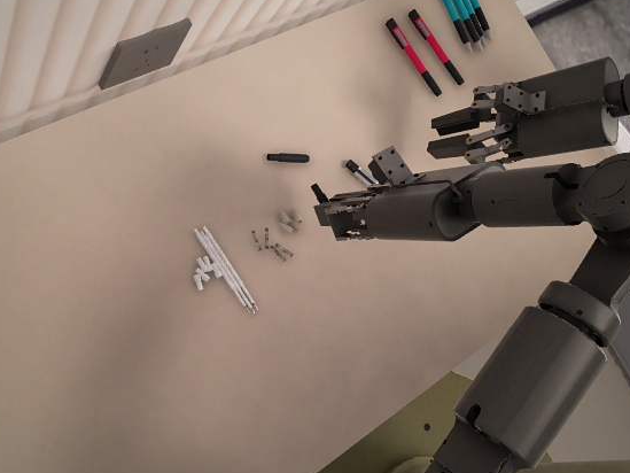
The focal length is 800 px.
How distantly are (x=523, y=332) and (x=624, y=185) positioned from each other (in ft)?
0.400

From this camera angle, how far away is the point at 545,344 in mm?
530

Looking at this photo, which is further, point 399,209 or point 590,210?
point 399,209

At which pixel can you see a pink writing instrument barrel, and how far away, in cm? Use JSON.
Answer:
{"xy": [402, 38], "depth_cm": 103.2}

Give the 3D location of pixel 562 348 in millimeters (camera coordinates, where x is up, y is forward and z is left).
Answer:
(-74, 527, -164)

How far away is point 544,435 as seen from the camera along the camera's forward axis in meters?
0.525

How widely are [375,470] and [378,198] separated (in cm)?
69.7

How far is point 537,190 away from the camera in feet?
1.926

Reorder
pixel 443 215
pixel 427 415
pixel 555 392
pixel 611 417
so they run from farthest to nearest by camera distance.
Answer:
pixel 611 417 → pixel 427 415 → pixel 443 215 → pixel 555 392

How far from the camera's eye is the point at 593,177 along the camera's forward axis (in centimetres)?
57.1

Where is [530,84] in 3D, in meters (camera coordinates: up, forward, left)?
(0.167, 0.869, -0.237)

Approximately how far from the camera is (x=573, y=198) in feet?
1.878

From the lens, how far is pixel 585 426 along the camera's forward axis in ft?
6.416

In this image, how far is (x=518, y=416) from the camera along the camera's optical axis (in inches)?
20.47

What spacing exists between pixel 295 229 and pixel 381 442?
552mm

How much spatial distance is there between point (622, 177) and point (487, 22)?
618 mm

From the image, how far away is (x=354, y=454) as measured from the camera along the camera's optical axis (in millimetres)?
1276

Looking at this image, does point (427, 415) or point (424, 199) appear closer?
point (424, 199)
